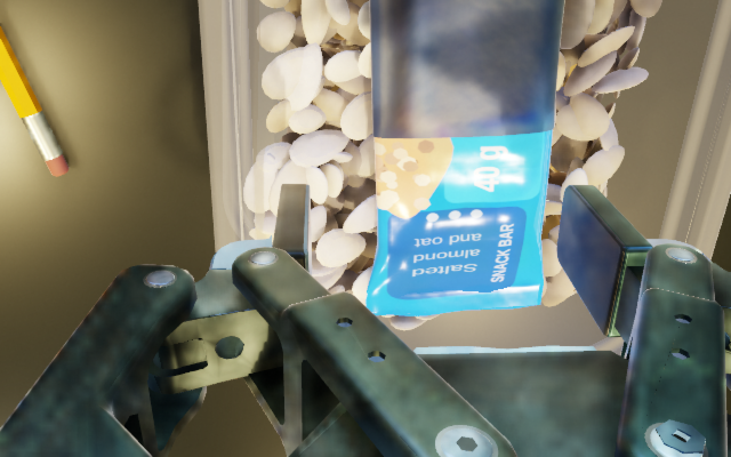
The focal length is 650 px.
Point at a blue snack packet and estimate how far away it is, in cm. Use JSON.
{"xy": [470, 56], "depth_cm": 18.0}
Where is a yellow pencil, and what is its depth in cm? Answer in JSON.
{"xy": [31, 121], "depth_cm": 23.5}
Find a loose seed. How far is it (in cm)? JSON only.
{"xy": [364, 216], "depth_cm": 20.7}
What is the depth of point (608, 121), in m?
0.208
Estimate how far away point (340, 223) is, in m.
0.220
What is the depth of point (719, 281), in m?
0.129
